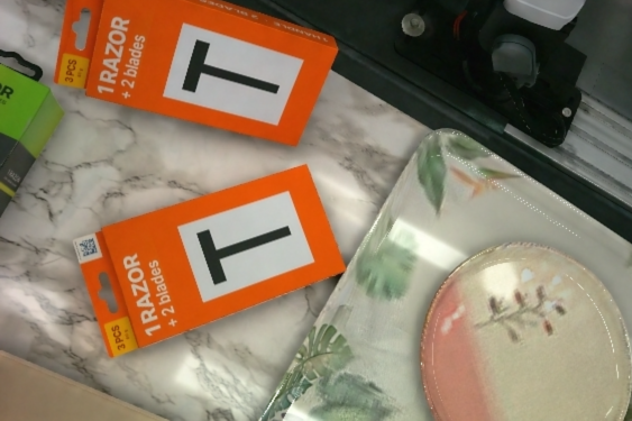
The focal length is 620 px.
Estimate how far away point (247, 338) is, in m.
0.522
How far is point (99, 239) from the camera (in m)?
0.496
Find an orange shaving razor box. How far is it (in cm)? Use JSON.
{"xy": [176, 76], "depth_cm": 48.9}
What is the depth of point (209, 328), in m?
0.517
